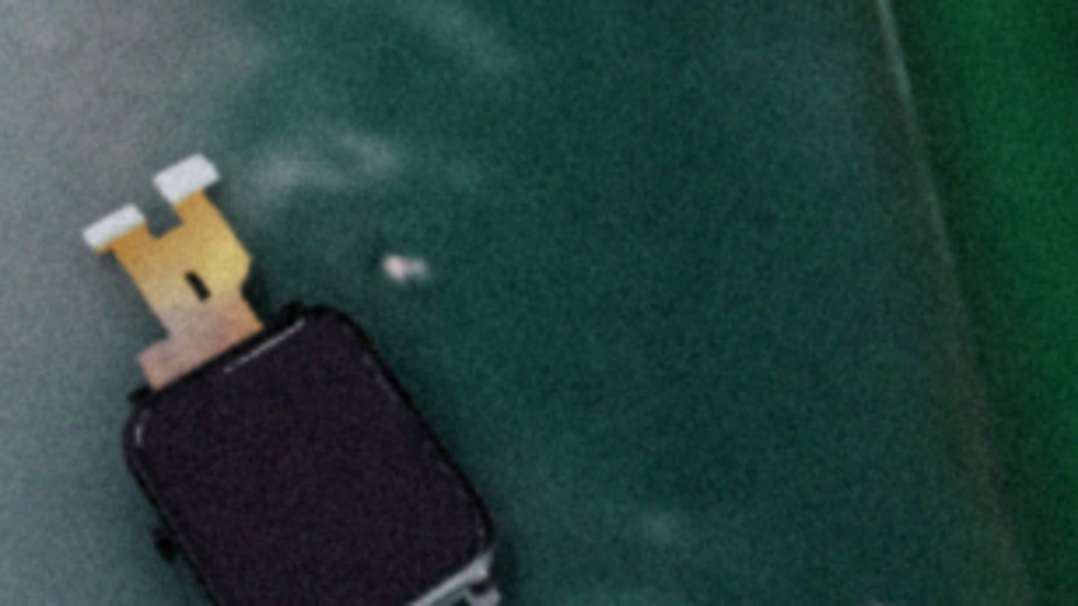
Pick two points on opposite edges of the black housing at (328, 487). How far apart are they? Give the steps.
Real size ≈ 3.8 cm
Endpoints: (192, 578), (429, 420)
Size in pixels = sqrt((429 - 192)^2 + (578 - 420)^2) = 285 px
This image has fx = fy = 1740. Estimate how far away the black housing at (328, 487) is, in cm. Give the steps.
Depth = focal length * real size / size in pixels = 1740 * 3.8 / 285 = 23.2 cm
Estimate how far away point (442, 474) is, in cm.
23.2
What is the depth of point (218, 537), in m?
0.227
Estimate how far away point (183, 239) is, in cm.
25.7
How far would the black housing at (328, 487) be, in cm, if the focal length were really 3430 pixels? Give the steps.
Depth = focal length * real size / size in pixels = 3430 * 3.8 / 285 = 45.7 cm
